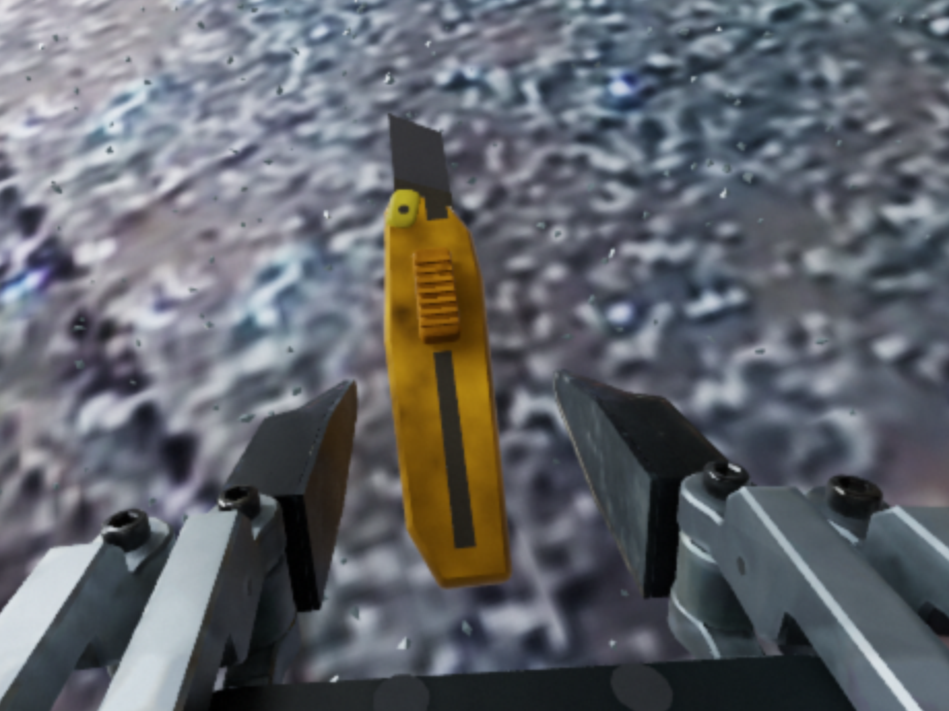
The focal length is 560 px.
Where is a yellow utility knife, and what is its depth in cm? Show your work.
Location: (456, 398)
Edge pixels: (385, 355), (488, 344)
Apparent size = √((488 − 385)² + (355 − 344)²) = 104 px
Actual size ≈ 2.5 cm
Distance = focal length × actual size / apparent size = 560 × 2.5 / 104 = 13.5 cm
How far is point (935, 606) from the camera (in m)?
0.051
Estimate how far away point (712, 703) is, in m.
0.043
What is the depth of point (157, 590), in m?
0.050
